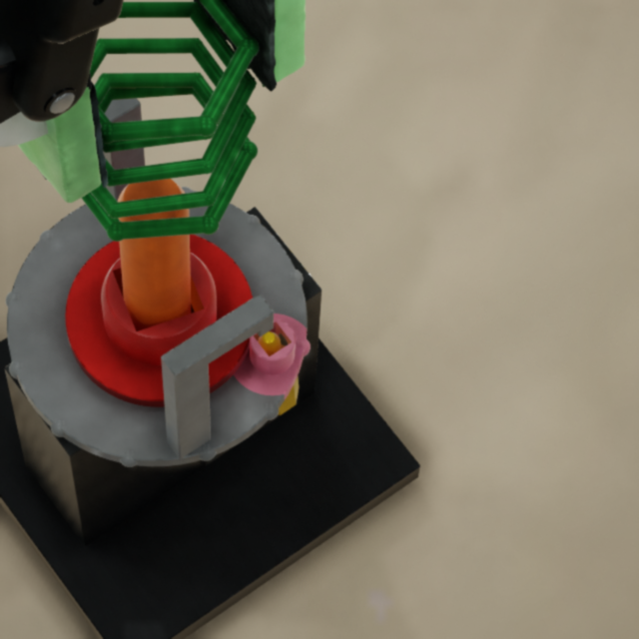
less depth (the surface at <466, 546> vs the spring @ <239, 151>)	spring @ <239, 151>
the surface at <369, 357>/the surface at <245, 319> farther from lens	surface at <369, 357>
depth reading for the surface at <523, 239> (inches)	25.0
estimated depth of the surface at <110, 531> (inches)	23.3
